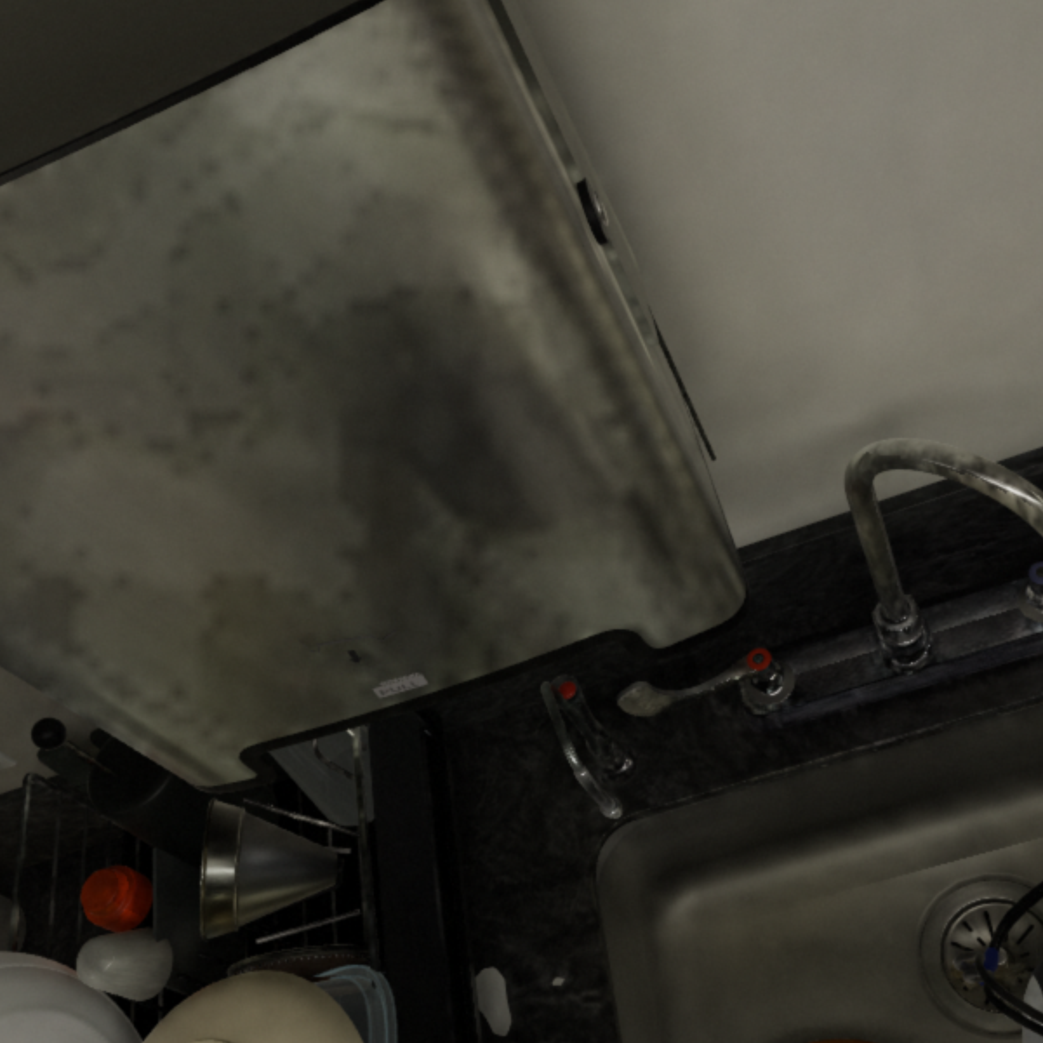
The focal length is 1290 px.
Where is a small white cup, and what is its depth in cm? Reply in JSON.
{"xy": [139, 976], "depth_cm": 82.9}
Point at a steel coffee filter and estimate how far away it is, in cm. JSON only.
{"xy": [284, 871], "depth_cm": 80.5}
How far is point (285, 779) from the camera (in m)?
1.05
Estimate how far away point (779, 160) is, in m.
0.65
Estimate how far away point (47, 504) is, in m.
0.47
